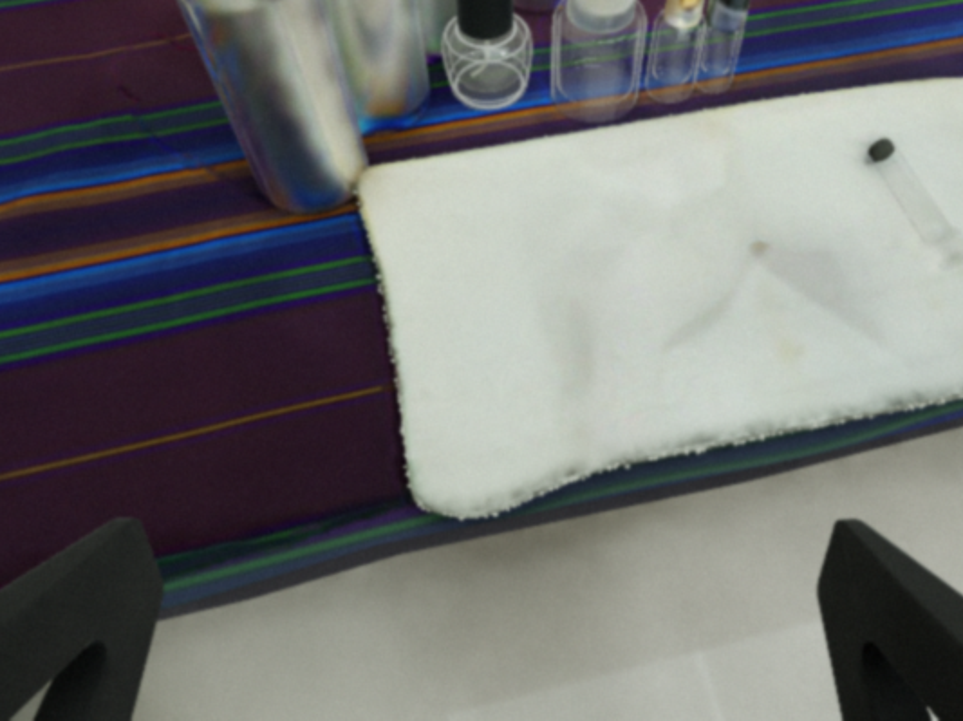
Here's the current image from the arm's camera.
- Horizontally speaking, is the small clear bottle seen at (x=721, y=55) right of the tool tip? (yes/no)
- Yes.
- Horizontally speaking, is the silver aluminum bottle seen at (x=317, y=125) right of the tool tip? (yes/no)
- No.
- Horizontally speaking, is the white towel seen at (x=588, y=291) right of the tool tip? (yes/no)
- Yes.
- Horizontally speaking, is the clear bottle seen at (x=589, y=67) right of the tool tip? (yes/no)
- Yes.
